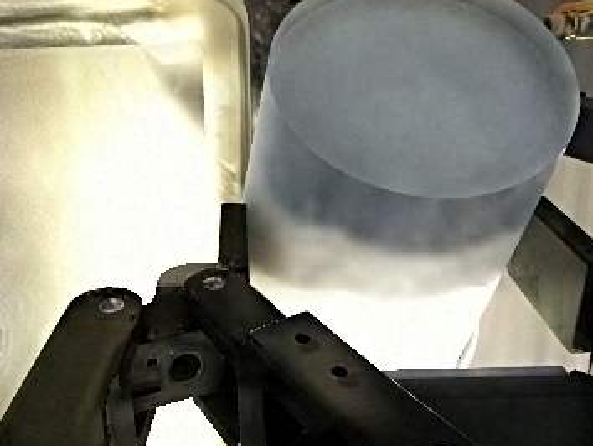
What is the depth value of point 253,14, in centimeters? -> Approximately 32.1 centimeters.
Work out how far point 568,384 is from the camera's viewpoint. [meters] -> Approximately 0.099 meters.
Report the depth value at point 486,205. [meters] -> Roughly 0.115 meters.
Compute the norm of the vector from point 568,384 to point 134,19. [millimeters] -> It comes to 418 millimeters.
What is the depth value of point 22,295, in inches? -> 19.7 inches.
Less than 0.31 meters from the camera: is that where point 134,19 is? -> No.
